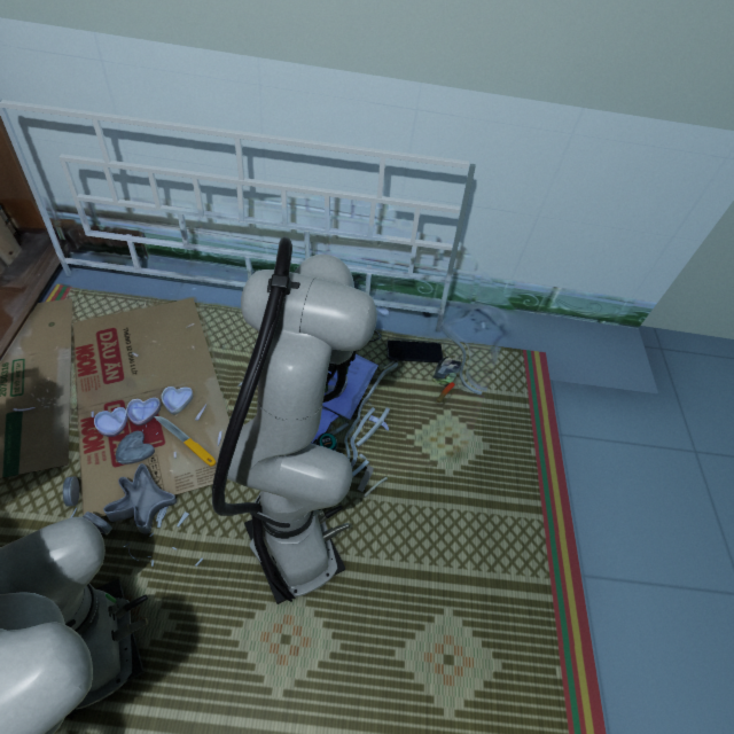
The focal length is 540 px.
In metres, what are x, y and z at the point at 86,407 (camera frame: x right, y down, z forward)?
(-0.755, 0.110, 1.455)

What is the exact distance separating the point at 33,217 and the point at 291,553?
1.36m

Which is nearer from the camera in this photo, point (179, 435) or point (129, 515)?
point (129, 515)

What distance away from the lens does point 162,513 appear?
1.30 metres

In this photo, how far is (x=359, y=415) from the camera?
1514mm

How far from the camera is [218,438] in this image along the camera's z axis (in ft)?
4.71

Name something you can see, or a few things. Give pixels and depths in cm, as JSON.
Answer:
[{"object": "flattened brown cardboard sheet", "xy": [156, 361], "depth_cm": 157.0}, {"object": "black smartphone", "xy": [424, 349], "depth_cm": 170.2}, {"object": "grey star shaped mold", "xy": [138, 497], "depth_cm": 131.1}, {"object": "grey heart shaped slab", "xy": [137, 450], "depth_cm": 138.3}, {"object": "yellow handled knife", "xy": [202, 452], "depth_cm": 139.7}]

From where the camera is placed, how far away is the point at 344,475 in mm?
995

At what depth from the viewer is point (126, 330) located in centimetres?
162.8

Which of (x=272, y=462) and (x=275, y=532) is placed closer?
(x=272, y=462)

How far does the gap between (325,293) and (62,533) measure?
573mm

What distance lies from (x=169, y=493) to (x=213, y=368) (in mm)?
404

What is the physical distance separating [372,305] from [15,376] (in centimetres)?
117.5

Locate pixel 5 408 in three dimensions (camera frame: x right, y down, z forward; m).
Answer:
(-0.959, 0.111, 1.431)

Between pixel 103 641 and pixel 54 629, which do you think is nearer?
pixel 54 629

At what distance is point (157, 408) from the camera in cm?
145.7

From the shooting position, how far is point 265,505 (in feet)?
3.62

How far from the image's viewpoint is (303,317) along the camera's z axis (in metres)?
0.84
